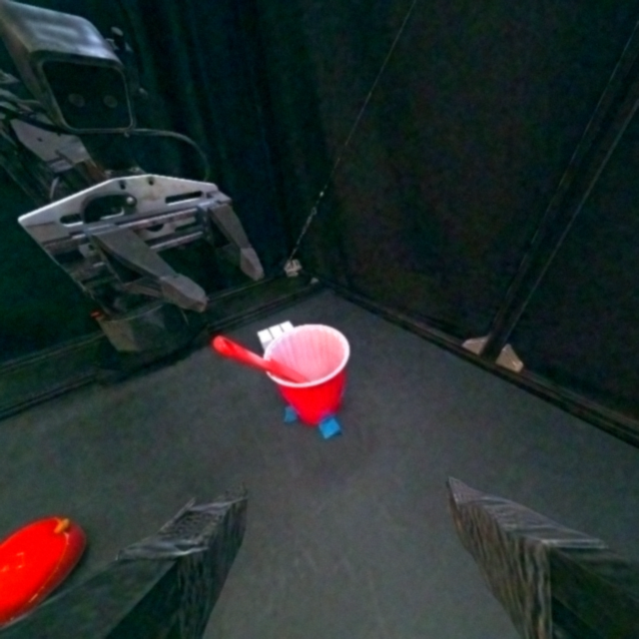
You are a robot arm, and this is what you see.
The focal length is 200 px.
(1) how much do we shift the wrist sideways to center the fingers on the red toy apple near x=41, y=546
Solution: Left: 0.234 meters
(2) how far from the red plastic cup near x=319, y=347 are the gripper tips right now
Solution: 0.224 meters
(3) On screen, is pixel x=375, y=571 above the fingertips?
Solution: No
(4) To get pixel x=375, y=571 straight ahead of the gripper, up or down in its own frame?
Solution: Down
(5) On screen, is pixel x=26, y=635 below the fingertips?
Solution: Yes
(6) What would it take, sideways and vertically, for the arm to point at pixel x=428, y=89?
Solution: Right: 0.131 meters, up: 0.344 meters
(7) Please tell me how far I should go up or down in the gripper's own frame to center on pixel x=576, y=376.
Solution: Down: 0.022 meters
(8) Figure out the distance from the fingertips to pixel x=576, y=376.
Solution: 0.369 meters
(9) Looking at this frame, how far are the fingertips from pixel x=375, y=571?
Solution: 0.187 meters
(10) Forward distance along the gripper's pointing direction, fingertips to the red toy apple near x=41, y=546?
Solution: 0.092 meters
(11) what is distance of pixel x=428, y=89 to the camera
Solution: 0.261 meters
